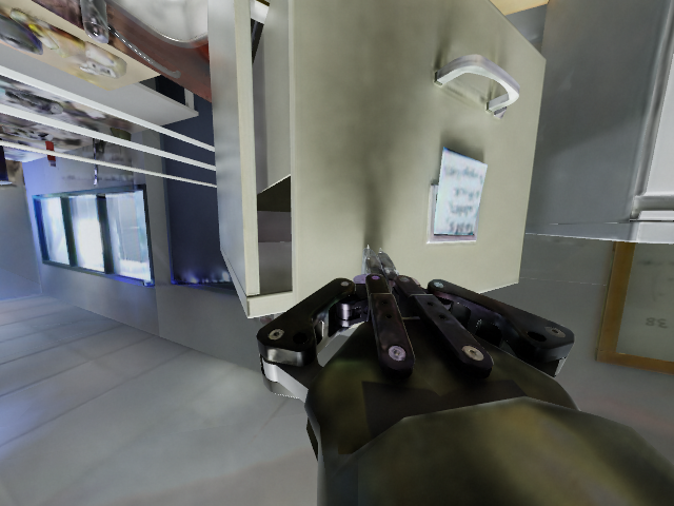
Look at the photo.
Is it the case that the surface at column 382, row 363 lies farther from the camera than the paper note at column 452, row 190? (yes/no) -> no
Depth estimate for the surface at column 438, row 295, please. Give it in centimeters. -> 12 cm
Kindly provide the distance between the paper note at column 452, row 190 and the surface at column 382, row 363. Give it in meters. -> 0.20 m
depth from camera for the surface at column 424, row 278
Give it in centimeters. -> 21 cm
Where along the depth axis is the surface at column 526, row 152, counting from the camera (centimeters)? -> 29 cm
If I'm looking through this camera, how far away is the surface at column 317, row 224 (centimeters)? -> 15 cm
